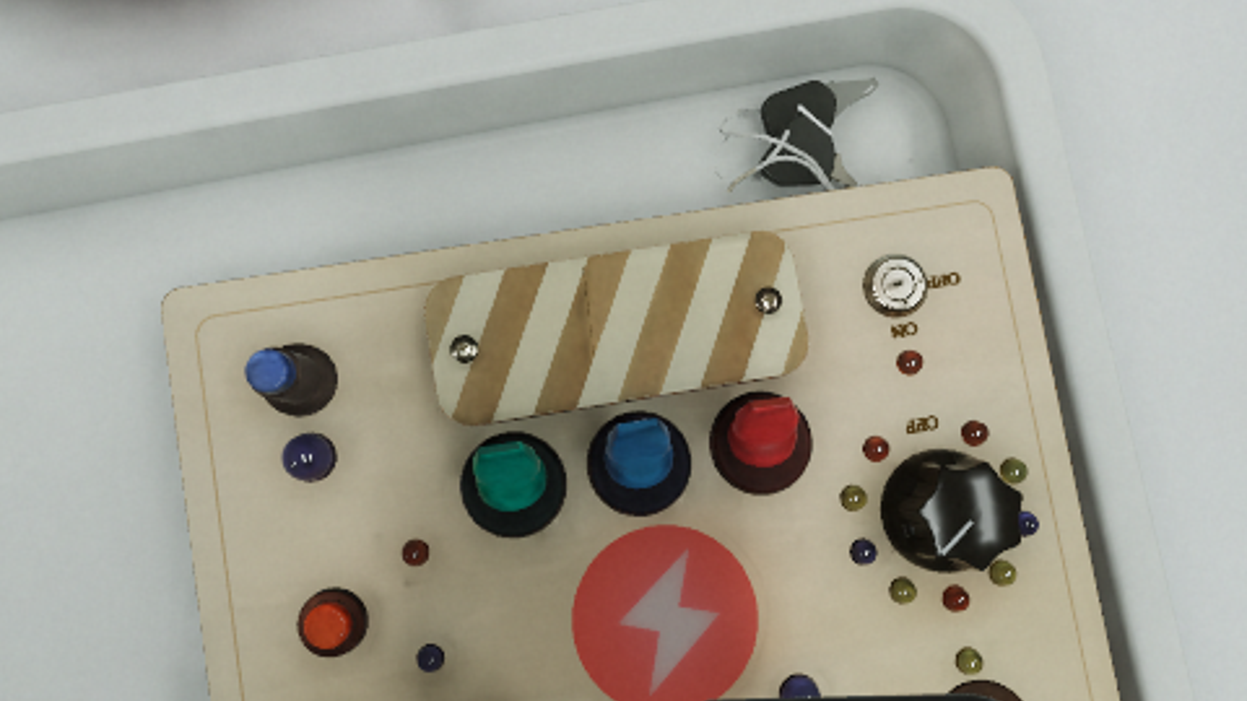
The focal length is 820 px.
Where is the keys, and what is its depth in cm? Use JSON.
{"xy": [801, 112], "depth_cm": 21.3}
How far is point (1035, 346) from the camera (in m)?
0.186
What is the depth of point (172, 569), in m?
0.201
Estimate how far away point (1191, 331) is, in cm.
22.5
